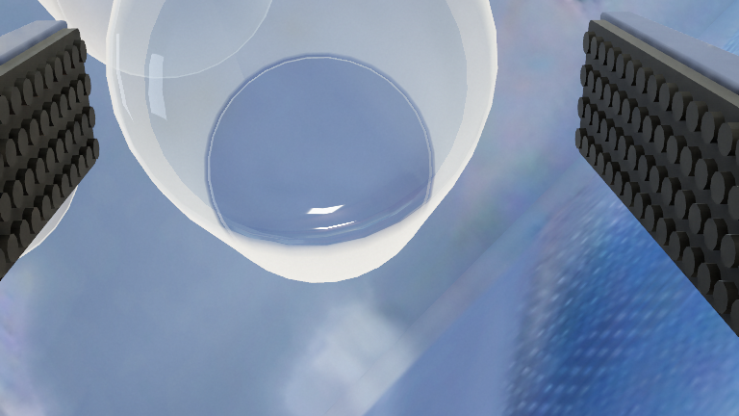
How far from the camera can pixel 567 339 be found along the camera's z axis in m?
0.173

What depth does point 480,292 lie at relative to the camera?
0.747 ft

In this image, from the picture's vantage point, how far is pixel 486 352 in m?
0.196

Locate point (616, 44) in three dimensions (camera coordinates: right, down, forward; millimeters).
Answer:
(33, -22, 113)

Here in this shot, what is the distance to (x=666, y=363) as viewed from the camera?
14.1cm

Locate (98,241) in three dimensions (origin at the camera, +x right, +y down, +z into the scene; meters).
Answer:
(-0.074, 0.009, 0.232)

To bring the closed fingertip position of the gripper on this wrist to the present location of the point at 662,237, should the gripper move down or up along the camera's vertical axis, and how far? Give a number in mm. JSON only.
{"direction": "down", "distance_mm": 23}

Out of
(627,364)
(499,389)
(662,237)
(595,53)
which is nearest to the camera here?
(662,237)

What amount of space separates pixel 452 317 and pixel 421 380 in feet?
0.080

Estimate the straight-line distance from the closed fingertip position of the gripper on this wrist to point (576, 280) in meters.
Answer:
0.084

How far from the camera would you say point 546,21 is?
242mm

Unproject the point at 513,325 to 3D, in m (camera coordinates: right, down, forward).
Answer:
(0.033, 0.027, 0.196)

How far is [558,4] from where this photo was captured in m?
0.242

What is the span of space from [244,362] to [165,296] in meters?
0.028

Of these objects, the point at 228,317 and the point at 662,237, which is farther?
the point at 228,317

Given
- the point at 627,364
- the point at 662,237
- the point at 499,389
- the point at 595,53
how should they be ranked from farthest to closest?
the point at 499,389, the point at 627,364, the point at 595,53, the point at 662,237

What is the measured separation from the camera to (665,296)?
0.517 feet

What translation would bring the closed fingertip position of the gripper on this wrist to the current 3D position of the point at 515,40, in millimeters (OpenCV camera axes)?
(46, -27, 107)

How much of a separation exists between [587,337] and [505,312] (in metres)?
0.038

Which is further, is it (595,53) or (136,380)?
(136,380)

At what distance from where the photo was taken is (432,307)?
23.4 centimetres

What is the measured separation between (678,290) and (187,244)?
131 millimetres

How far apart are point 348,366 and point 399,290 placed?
25 millimetres

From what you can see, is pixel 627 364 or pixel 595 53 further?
pixel 627 364

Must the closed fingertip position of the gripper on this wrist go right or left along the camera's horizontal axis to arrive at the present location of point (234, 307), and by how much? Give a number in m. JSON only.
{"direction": "left", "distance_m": 0.032}

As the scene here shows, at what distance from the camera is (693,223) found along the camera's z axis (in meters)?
0.087
